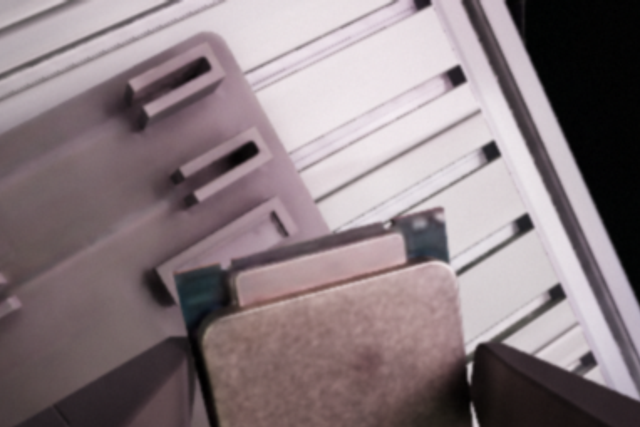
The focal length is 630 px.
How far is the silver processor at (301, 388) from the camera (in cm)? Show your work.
Physical size ≈ 4.4 cm
Endpoints: (206, 412), (465, 349)
Apparent size = √((465 - 206)² + (412 - 349)²) = 267 px
Distance = focal length · physical size / apparent size = 630 · 4.4 / 267 = 10.4 cm
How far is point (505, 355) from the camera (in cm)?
9.7
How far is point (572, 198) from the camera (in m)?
0.322
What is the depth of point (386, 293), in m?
0.099
